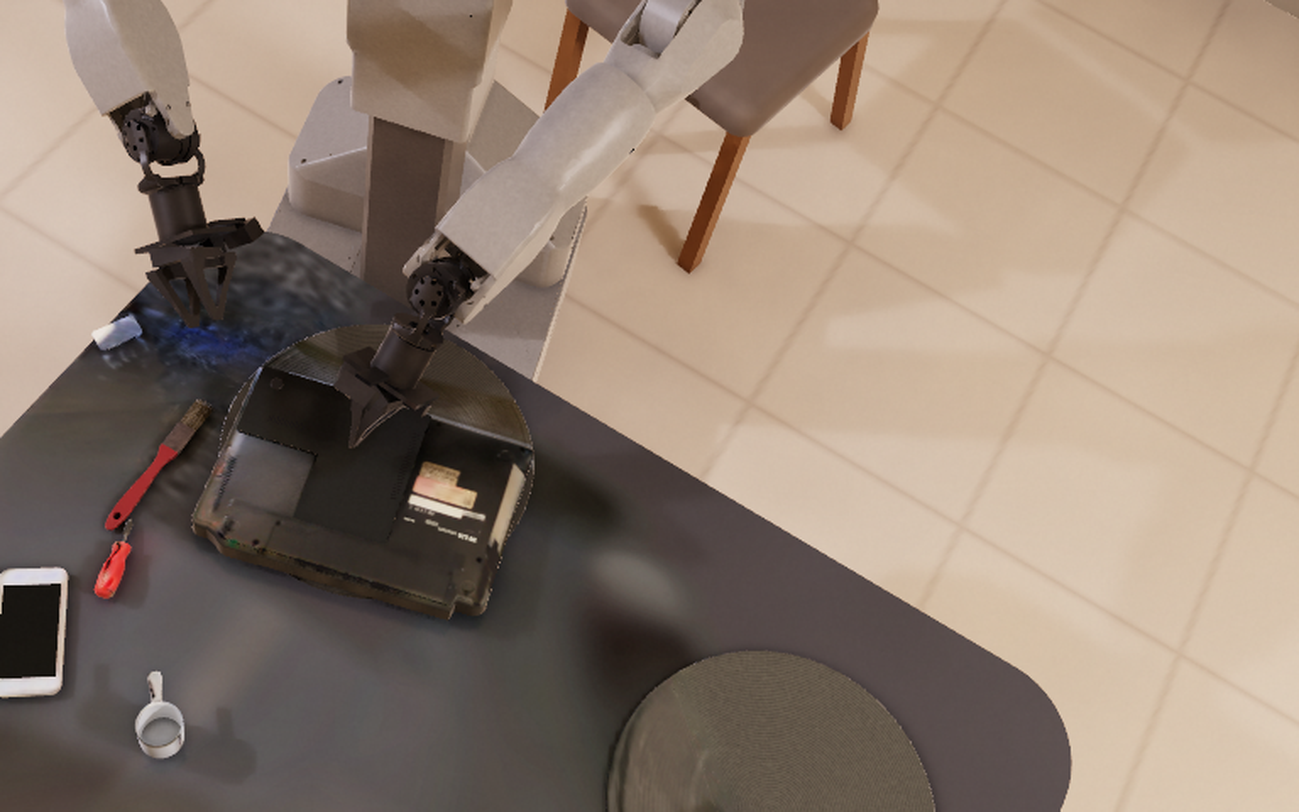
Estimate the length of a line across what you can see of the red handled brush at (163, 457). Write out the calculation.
True span ~ 19.1 cm
Endpoints: (106, 529), (206, 403)
Apparent span = sqrt((206 - 106)**2 + (529 - 403)**2) = 161 px
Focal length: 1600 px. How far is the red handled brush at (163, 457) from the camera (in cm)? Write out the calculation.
Distance = focal length * true span / apparent span = 1600 * 19.1 / 161 = 189.8 cm
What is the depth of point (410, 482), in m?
1.88
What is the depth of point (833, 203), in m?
3.26
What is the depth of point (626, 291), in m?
3.06
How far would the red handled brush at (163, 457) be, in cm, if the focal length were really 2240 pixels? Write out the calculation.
Distance = focal length * true span / apparent span = 2240 * 19.1 / 161 = 265.7 cm
